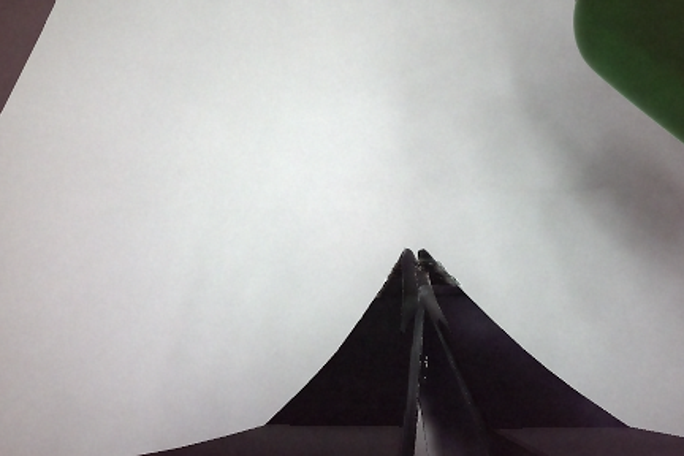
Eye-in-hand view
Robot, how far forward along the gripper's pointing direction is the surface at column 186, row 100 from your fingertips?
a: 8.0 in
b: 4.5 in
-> b
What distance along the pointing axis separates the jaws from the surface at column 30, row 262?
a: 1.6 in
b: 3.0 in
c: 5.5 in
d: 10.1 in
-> a
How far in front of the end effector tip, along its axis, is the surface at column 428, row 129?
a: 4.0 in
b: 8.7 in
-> a
